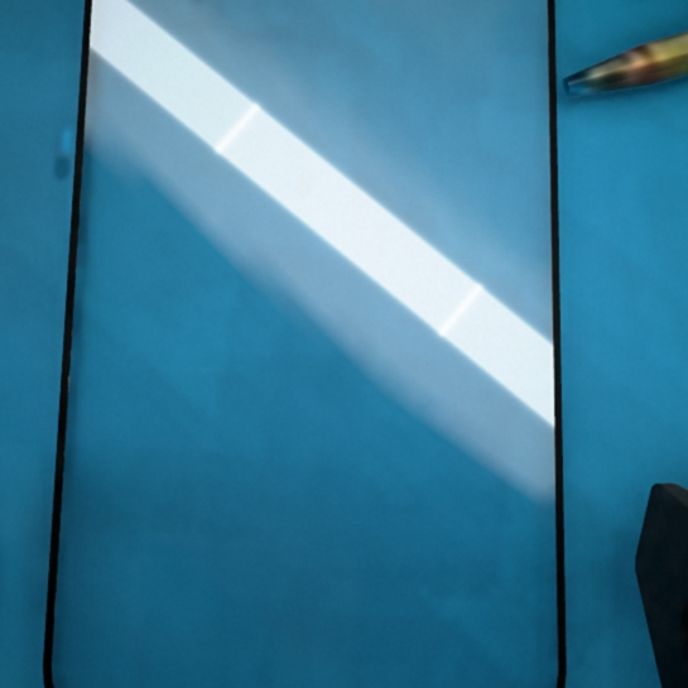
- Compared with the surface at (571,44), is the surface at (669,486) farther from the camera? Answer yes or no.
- no
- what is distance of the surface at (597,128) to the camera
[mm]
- 138 mm
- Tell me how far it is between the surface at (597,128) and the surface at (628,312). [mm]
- 29 mm
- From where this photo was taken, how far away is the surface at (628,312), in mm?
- 134 mm
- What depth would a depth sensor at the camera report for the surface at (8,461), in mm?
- 130 mm
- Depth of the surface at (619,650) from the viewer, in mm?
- 128 mm
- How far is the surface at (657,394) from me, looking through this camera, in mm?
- 133 mm
